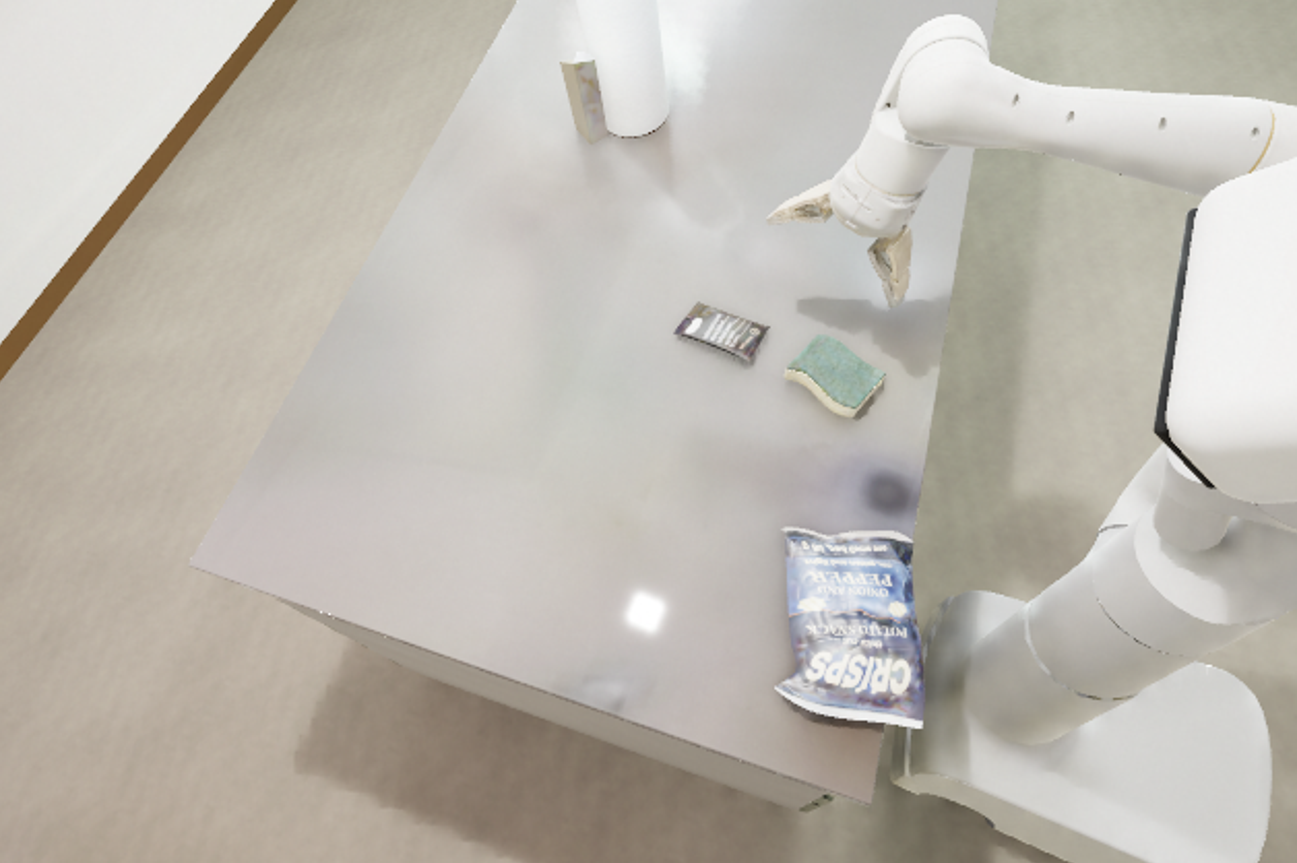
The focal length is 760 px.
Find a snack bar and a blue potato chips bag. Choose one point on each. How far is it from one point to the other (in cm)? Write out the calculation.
Snack bar: pixel (697, 325), depth ≈ 110.7 cm
Blue potato chips bag: pixel (851, 641), depth ≈ 83.6 cm
Difference across the image ≈ 39.6 cm
Depth difference = 110.7 - 83.6 = 27.1 cm
Distance = √(difference across the image² + depth difference²) = √(39.6² + 27.1²) = 48.0 cm
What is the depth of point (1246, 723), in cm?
124.7
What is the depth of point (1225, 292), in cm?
48.5
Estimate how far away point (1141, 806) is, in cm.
121.8
